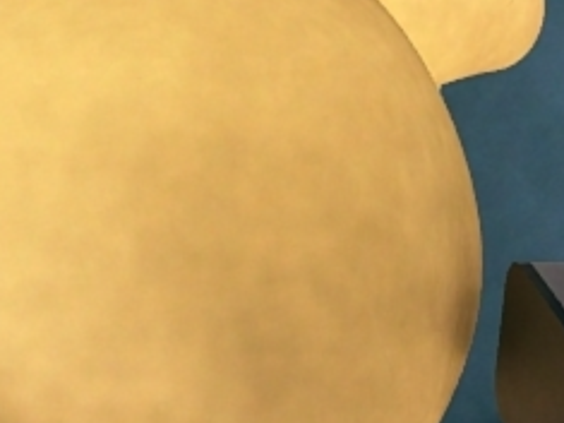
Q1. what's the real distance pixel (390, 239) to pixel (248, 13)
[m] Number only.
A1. 0.029

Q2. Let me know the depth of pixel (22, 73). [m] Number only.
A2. 0.122

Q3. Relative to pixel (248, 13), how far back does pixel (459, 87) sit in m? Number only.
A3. 0.191

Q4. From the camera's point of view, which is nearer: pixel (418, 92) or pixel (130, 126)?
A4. pixel (130, 126)

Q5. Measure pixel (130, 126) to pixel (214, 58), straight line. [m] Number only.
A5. 0.012

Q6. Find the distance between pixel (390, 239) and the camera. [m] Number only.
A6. 0.129

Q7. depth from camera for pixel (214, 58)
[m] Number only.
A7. 0.122

